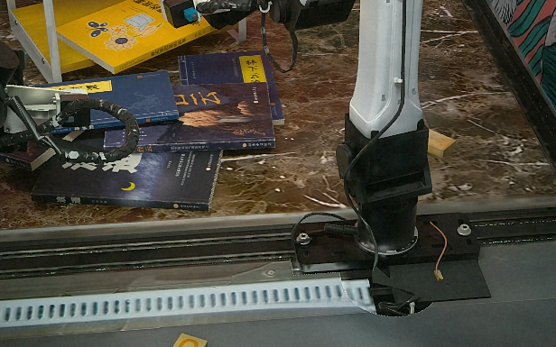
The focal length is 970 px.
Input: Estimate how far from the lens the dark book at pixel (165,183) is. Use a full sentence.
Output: Judging by eye, the dark book at pixel (165,183) is 115.1 cm from the camera.
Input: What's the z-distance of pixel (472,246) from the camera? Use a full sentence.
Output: In camera coordinates, pixel (472,246) has a depth of 105.2 cm.
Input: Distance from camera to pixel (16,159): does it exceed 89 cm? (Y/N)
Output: Y
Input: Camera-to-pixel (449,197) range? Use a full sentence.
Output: Seen from the camera, pixel (449,197) lies at a depth of 114.7 cm.
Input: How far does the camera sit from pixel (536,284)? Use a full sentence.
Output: Relative to the camera, pixel (536,284) sits at a depth of 102.3 cm.
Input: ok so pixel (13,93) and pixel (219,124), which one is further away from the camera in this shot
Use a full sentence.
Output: Out of pixel (13,93) and pixel (219,124), the one further from the camera is pixel (219,124).
